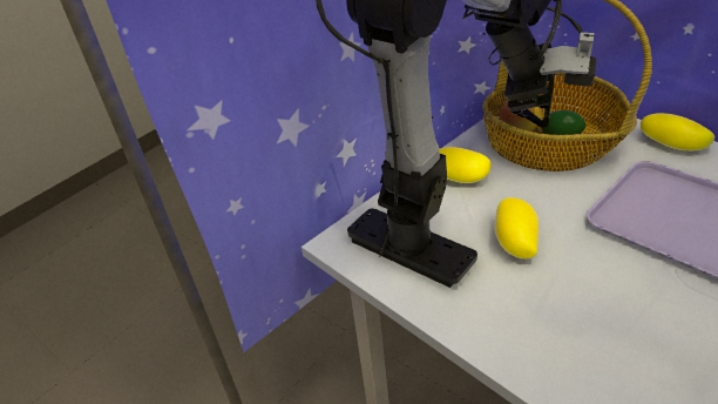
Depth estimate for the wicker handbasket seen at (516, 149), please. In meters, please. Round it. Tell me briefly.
1.0 m or so.
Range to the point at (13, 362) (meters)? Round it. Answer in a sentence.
Its depth is about 1.7 m.
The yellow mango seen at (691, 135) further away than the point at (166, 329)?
no
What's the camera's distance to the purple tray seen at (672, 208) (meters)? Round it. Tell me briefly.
0.9 m from the camera.
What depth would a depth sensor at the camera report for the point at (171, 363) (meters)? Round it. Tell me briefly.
1.6 m.
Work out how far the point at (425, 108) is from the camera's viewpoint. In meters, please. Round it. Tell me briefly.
0.7 m from the camera.
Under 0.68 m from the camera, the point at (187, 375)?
no
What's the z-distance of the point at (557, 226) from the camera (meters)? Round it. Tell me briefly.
0.9 m or so.
